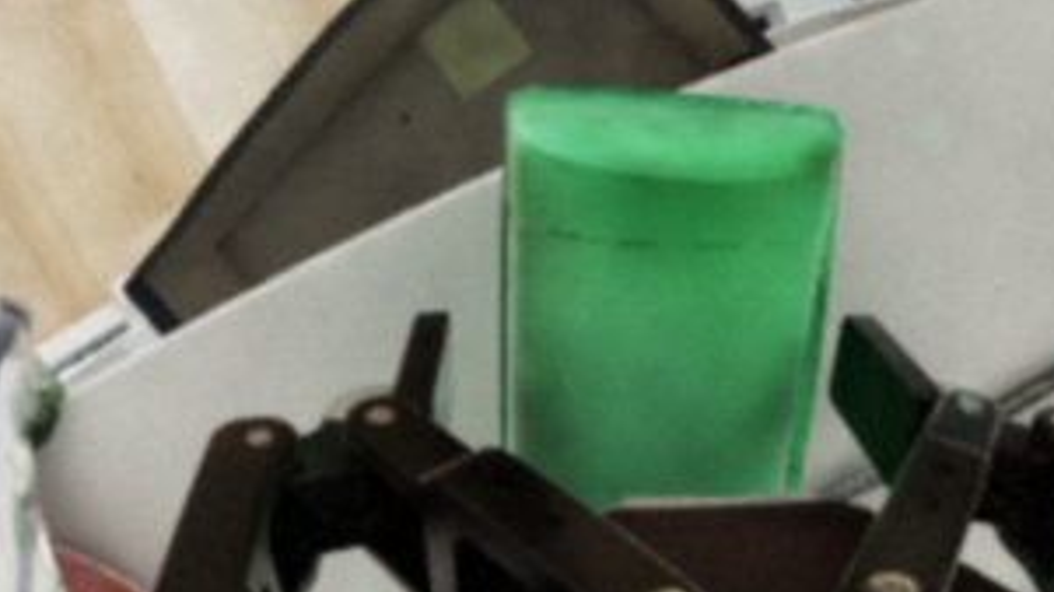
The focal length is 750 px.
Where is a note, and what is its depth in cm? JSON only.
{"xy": [463, 40], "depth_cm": 40.7}
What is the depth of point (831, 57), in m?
0.23
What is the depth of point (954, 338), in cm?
25.7
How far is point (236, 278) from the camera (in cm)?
43.4
